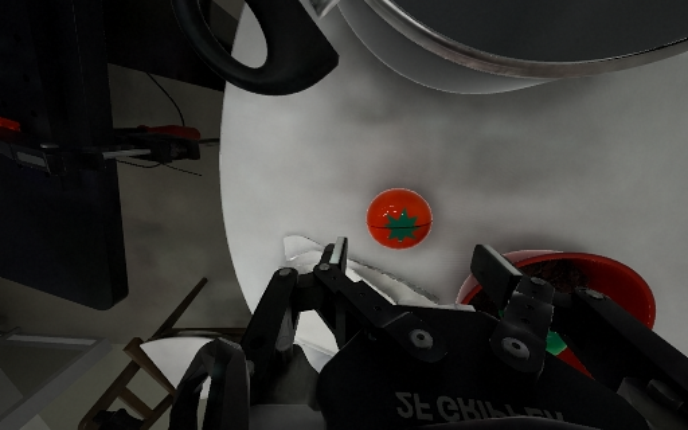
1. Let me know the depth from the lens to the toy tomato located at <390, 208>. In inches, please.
approx. 7.6 inches
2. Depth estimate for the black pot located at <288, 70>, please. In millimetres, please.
approx. 106 millimetres
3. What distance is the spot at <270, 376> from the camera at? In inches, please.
approx. 2.7 inches
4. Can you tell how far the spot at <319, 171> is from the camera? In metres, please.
approx. 0.230 metres
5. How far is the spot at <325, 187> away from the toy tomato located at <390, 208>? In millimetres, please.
approx. 76 millimetres
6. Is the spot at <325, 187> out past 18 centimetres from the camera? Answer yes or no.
yes
